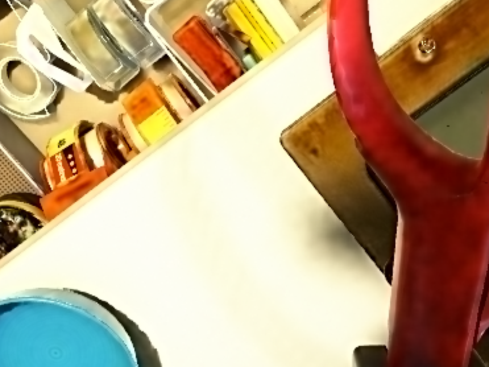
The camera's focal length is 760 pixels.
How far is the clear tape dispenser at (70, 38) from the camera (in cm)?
51.5
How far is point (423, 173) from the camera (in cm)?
12.5
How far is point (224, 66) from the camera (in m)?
0.553
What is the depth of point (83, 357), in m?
0.476
